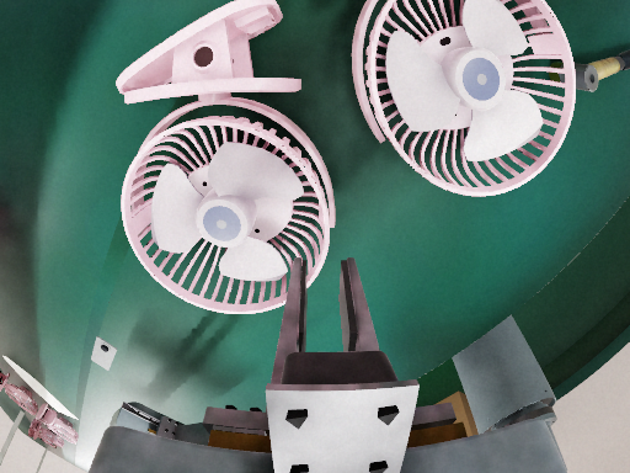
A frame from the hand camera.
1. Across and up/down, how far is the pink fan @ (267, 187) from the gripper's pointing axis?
Shift 0.039 metres to the left and 0.028 metres up.
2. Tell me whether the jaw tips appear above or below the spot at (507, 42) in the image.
The jaw tips appear below the spot at (507, 42) in the image.
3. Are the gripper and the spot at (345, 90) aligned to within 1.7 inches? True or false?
false
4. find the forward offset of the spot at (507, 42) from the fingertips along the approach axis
Approximately 0.069 metres.
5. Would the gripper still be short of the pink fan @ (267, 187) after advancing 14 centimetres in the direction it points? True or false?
false
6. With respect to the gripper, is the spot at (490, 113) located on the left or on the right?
Right.
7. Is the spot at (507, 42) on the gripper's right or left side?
The spot at (507, 42)? right.
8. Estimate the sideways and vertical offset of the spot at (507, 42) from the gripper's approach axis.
To line the gripper up with the spot at (507, 42) in its own frame, it should move 0.133 metres to the right and 0.148 metres up.
